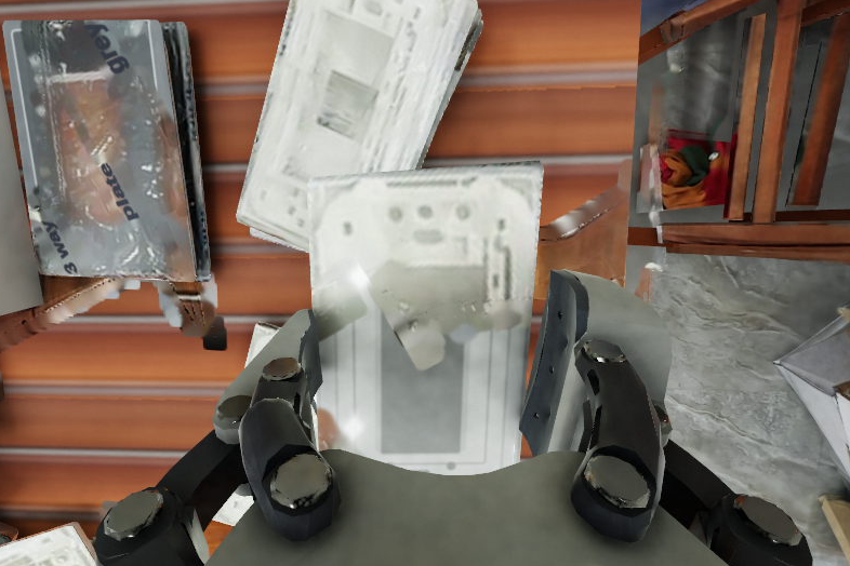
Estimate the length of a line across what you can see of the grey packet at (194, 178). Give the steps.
Physical size ≈ 13.2 cm
Edges: (173, 21), (208, 281)
Size in pixels = √((208 - 173)² + (281 - 21)²) = 262 px
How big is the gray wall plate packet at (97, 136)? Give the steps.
Physical size ≈ 12.4 cm
Edges: (82, 20), (117, 278)
Size in pixels = √((117 - 82)² + (278 - 20)²) = 260 px
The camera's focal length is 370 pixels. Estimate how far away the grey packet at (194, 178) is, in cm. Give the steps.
Depth = focal length · physical size / size in pixels = 370 · 13.2 / 262 = 18.6 cm
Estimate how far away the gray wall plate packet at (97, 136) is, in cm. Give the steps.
Depth = focal length · physical size / size in pixels = 370 · 12.4 / 260 = 17.6 cm
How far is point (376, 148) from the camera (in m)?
0.167
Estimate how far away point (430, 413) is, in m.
0.129
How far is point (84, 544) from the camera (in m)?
0.229
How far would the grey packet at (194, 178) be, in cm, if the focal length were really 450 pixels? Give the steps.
Depth = focal length · physical size / size in pixels = 450 · 13.2 / 262 = 22.7 cm
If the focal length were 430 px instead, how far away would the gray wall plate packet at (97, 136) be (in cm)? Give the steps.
Depth = focal length · physical size / size in pixels = 430 · 12.4 / 260 = 20.5 cm
